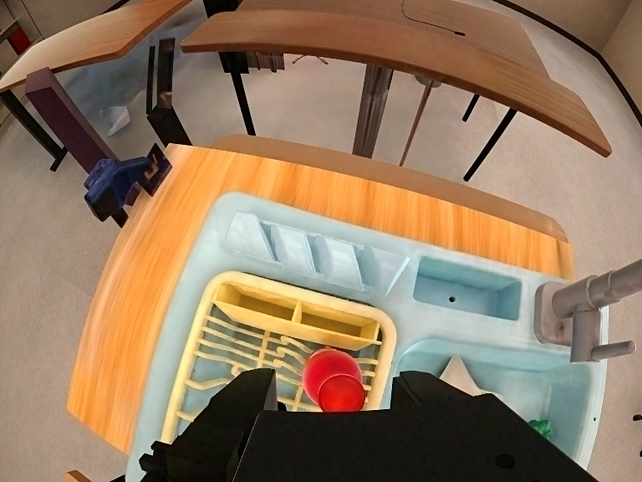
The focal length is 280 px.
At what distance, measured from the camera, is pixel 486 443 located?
1.7 cm

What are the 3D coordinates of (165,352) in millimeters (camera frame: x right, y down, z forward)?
(-110, 79, 169)

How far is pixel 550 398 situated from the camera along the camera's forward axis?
189mm

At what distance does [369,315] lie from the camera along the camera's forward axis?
0.567 feet

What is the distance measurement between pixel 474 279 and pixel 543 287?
0.203ft

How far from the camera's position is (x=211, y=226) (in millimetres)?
206

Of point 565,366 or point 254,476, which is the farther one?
point 565,366

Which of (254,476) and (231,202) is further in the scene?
(231,202)

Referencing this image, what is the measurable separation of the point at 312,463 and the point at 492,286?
0.250 m

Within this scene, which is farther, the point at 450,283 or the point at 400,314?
the point at 450,283

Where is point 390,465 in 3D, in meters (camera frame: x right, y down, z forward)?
(0.005, 0.017, 0.017)

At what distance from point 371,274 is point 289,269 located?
2.15 inches

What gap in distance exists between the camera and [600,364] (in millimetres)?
154

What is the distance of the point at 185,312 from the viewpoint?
0.181 m

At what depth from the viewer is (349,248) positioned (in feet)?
0.580

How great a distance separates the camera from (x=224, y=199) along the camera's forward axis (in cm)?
21.5

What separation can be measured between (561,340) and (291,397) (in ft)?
0.743
